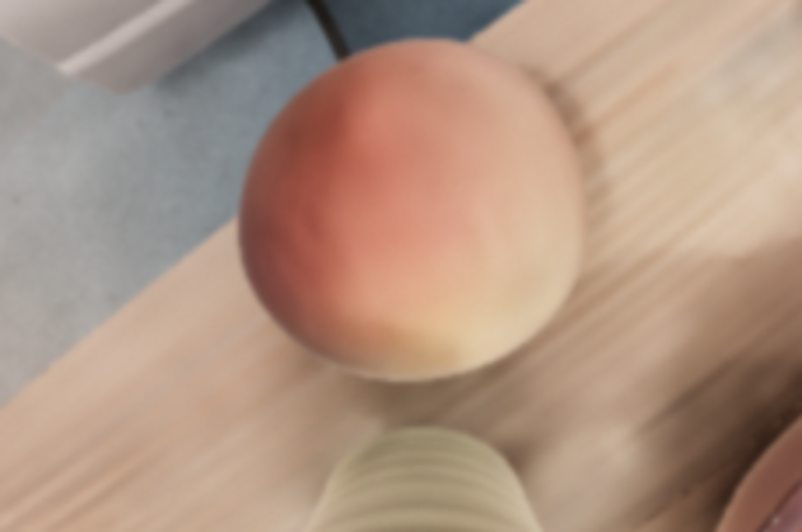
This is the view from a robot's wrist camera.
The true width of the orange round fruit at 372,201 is 6.9 cm.
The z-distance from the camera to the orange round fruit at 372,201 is 12.7 cm.
